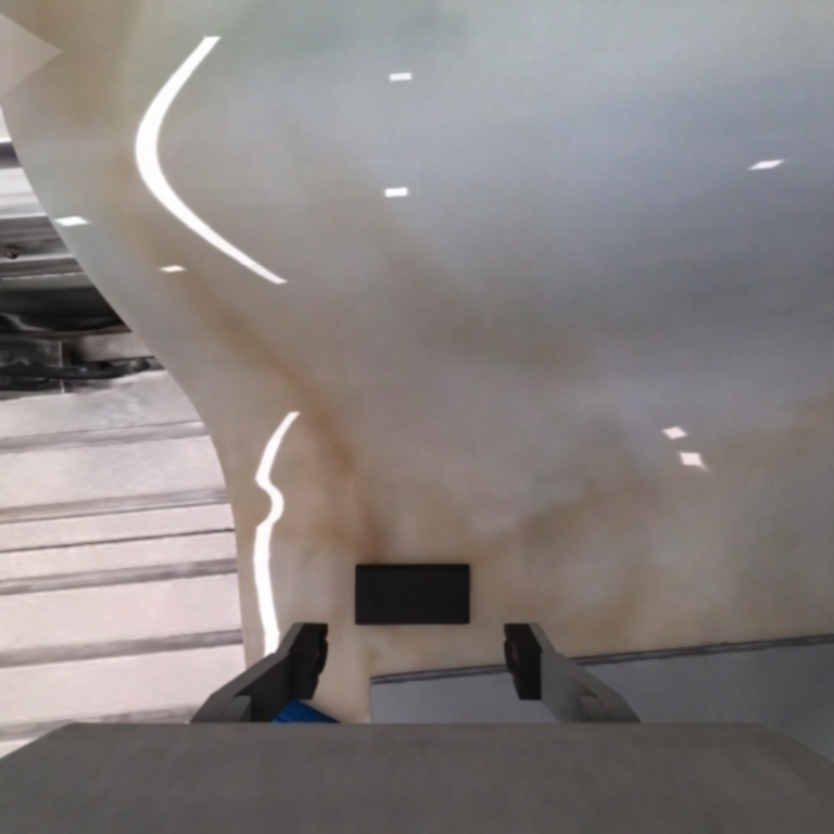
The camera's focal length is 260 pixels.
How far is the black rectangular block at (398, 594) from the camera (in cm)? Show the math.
True size ≈ 6.3 cm
Edges: (355, 594), (470, 594)
Size in the image = 470 - 355 = 115 px
Distance = focal length · true size / size in the image = 260 · 6.3 / 115 = 14.2 cm
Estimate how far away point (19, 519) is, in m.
0.158
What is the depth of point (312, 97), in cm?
7.4
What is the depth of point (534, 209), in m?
0.086
